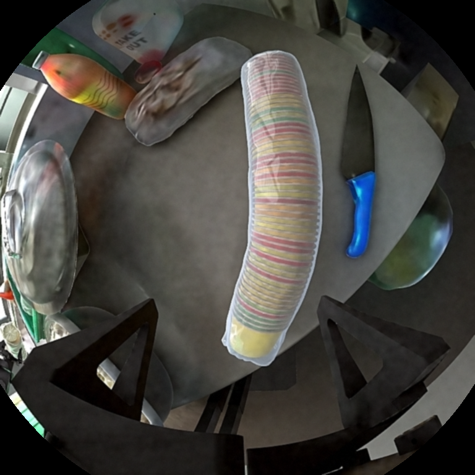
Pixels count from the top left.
Measured against the claw, the orange sauce bottle located at (96, 85) lies left.
From the hand's current position, the pot lid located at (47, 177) is to the left.
To bring the jaws onto the pot lid vertically in the wrist view, the gripper should travel 94 millimeters up.
Moving straight along its axis, the tool tip reaches the level of the orange sauce bottle located at (96, 85) after 211 millimeters.
Horizontally, the blue handled knife is offset from the gripper to the right.
The along-axis distance from the fingertips to the blue handled knife works out to 177 millimeters.
